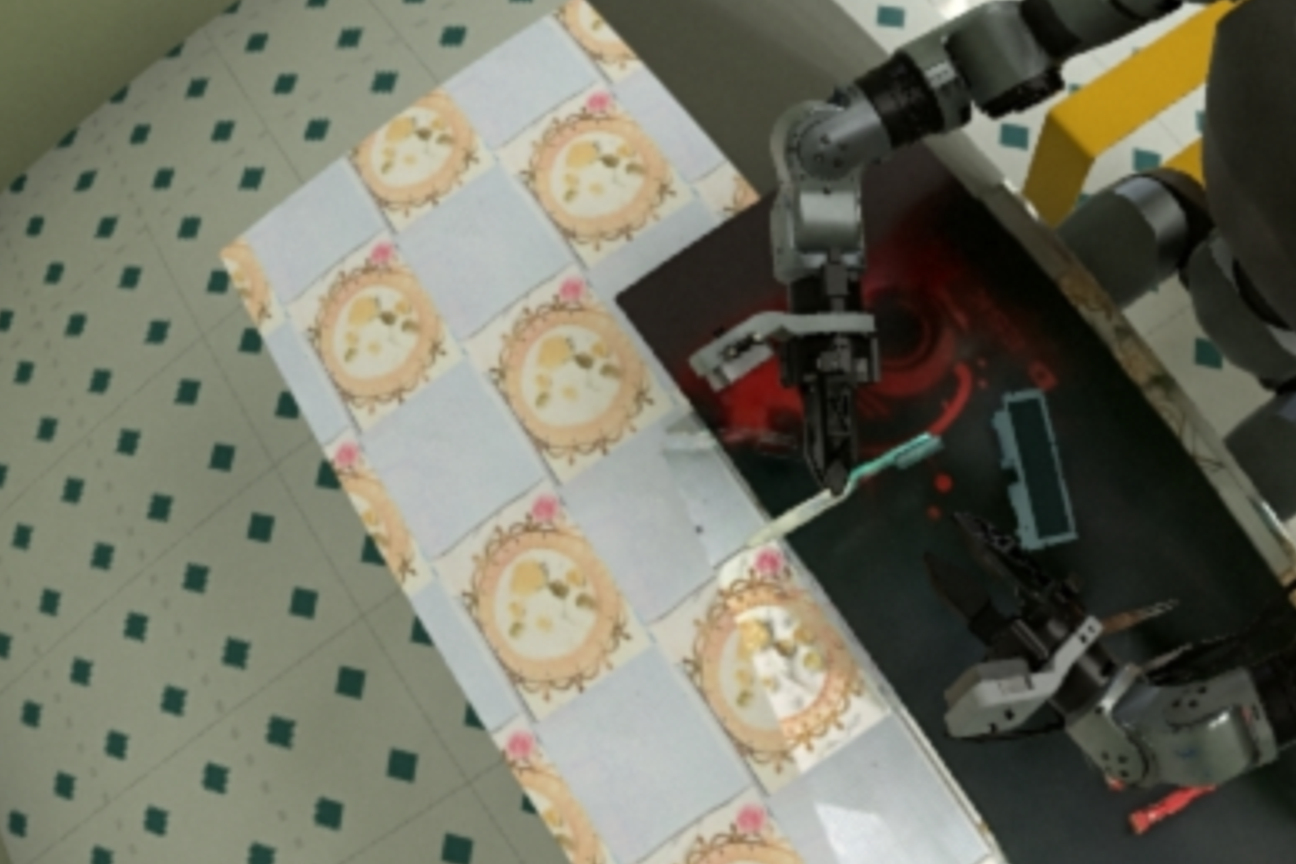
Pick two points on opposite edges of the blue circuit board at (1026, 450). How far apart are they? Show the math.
Real size: about 12.0 cm
Opposite edges: (1014, 395), (1049, 545)
Apparent size = sqrt((1049 - 1014)^2 + (545 - 395)^2) = 154 px
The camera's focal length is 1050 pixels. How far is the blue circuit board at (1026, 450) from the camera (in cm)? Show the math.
Depth = focal length * real size / apparent size = 1050 * 12.0 / 154 = 81.8 cm
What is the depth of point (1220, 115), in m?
0.490
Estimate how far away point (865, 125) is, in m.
0.604
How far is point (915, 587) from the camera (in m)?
0.777
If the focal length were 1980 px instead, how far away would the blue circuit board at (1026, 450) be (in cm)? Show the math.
Depth = focal length * real size / apparent size = 1980 * 12.0 / 154 = 154.3 cm
